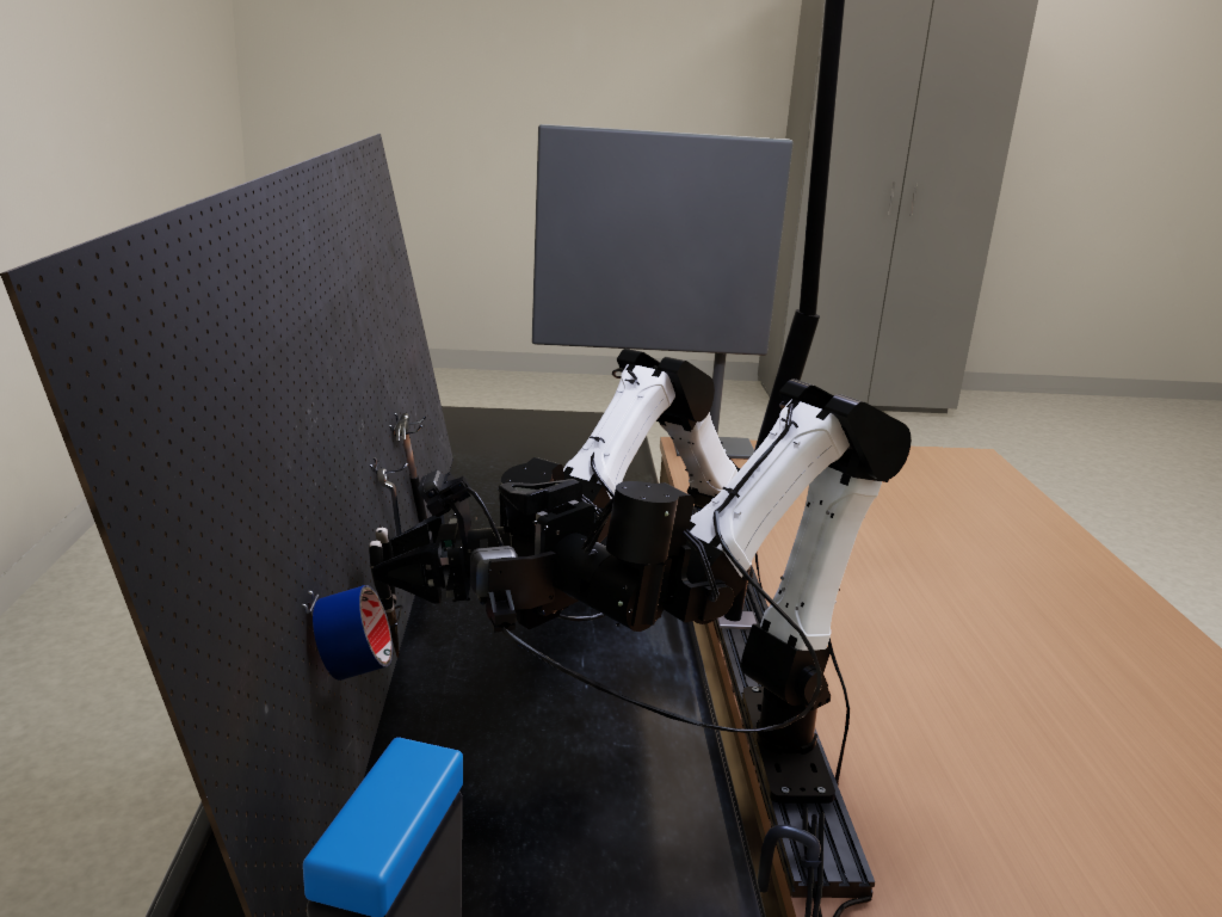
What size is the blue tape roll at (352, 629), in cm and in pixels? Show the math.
True span ≈ 8.2 cm
Opposite edges: (340, 592), (364, 673)
Span in pixels = √((364 - 340)² + (673 - 592)²) = 84 px
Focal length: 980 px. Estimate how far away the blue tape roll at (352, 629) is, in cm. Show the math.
Depth = focal length · true span / span in pixels = 980 · 8.2 / 84 = 95.7 cm
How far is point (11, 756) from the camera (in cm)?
214.4
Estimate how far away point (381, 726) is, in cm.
113.4
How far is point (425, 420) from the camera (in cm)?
168.9
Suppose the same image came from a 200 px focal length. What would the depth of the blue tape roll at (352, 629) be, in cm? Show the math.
Depth = focal length · true span / span in pixels = 200 · 8.2 / 84 = 19.5 cm
